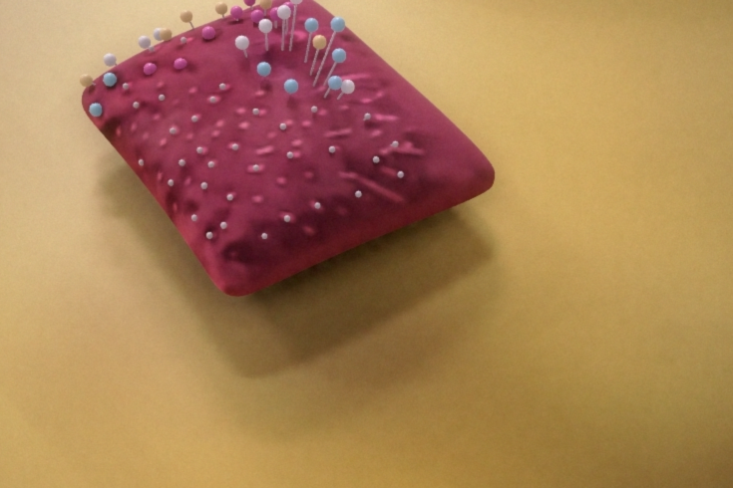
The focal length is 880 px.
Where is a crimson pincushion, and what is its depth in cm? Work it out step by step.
Pixel: (252, 112)
Endpoints: (202, 25), (366, 241)
Size in pixels = sqrt((366 - 202)**2 + (241 - 25)**2) = 271 px
True size ~ 7.7 cm
Distance from the camera = focal length * true size / size in pixels = 880 * 7.7 / 271 = 25.0 cm
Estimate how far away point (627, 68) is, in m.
0.308
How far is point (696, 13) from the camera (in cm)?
32.6
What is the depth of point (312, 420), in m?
0.228
